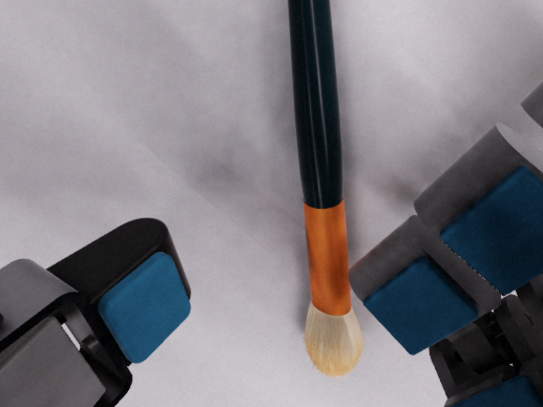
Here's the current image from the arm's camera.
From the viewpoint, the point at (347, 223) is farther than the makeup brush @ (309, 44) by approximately 4.3cm.
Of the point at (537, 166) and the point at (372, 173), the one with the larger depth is the point at (372, 173).
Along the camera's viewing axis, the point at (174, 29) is 10.4cm out.
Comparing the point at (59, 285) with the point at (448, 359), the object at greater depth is the point at (448, 359).
